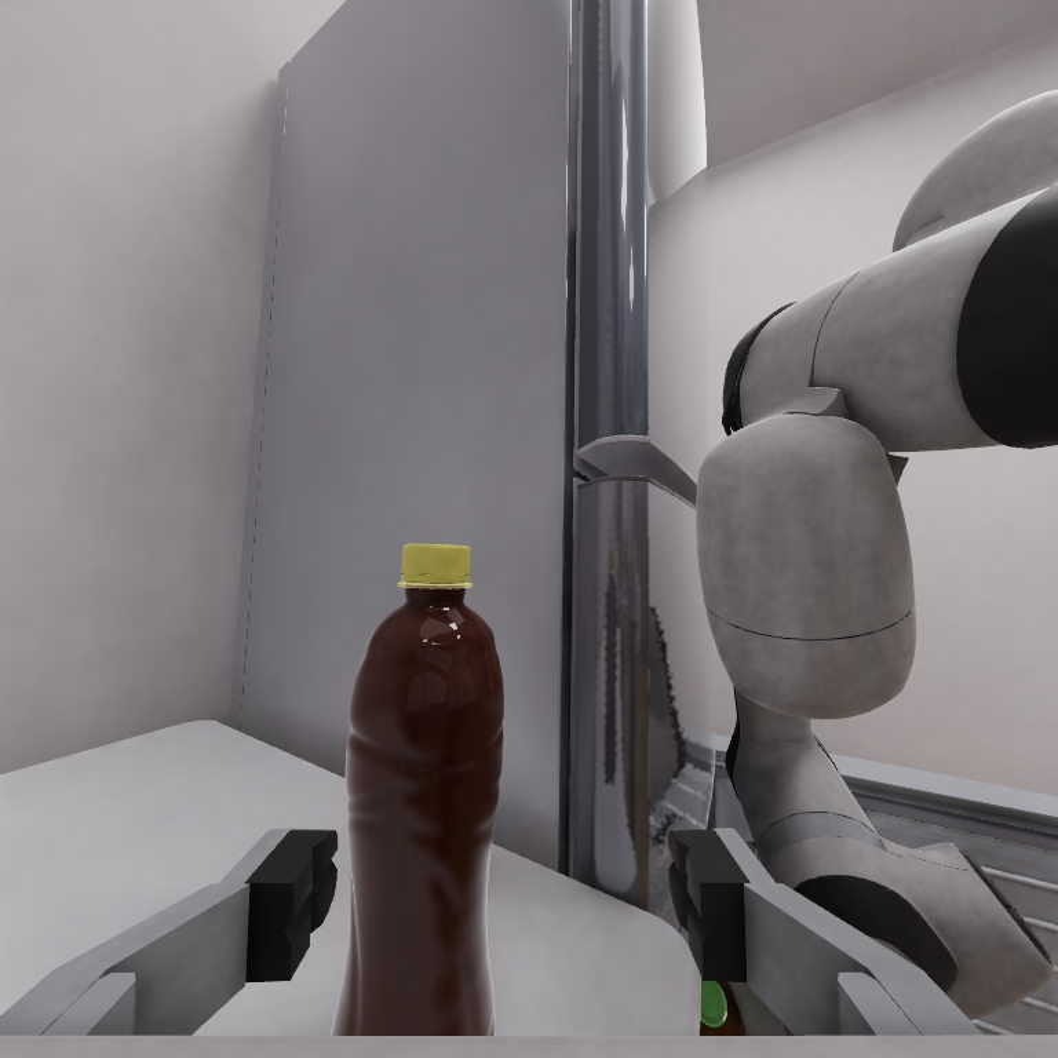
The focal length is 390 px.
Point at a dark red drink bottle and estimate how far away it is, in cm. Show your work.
Pixel: (401, 748)
Opposite edges: (346, 807), (495, 811)
Span in pixels = √((495 − 346)² + (811 − 807)²) = 149 px
Actual span ≈ 5.7 cm
Distance from the camera = focal length × actual span ÷ span in pixels = 390 × 5.7 ÷ 149 = 14.9 cm
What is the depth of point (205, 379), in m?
0.534
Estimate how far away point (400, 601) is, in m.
0.398
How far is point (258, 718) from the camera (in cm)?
50.8
